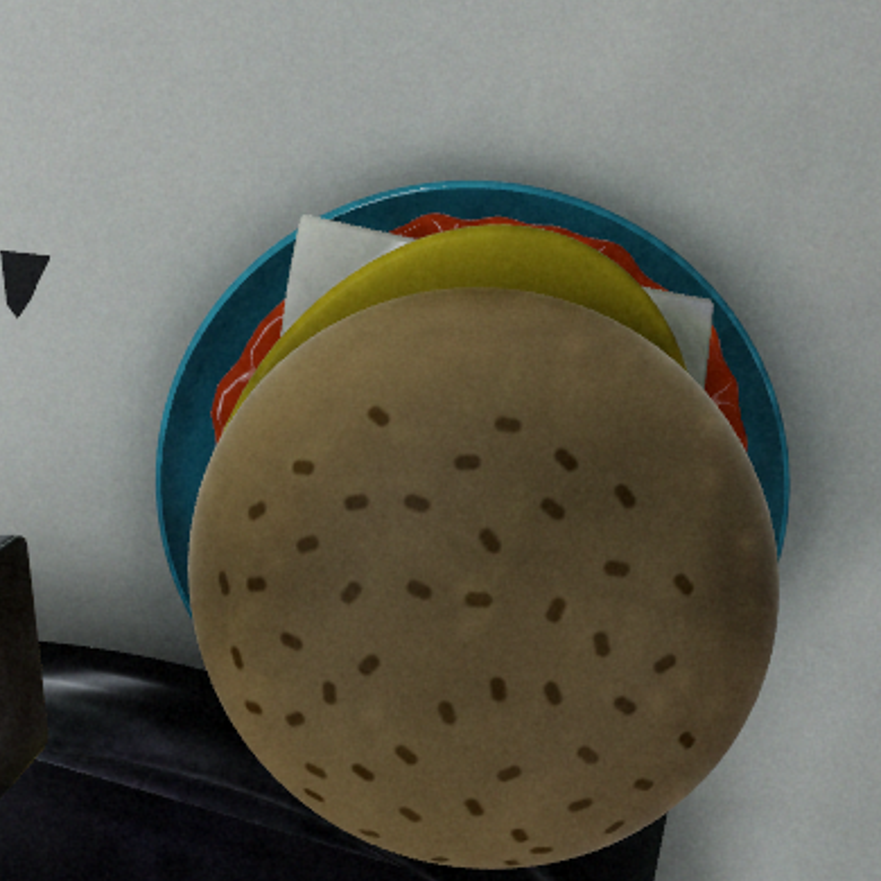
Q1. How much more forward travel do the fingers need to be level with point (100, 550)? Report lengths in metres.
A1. Something like 0.061 metres.

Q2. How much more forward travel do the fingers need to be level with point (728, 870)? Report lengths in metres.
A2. Something like 0.062 metres.

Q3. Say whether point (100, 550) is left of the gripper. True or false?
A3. true

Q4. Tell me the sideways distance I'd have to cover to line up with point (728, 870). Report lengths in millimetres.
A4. 42 millimetres right, approximately.

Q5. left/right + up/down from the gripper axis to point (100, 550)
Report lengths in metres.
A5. You'd move 0.068 metres left and 0.017 metres down.

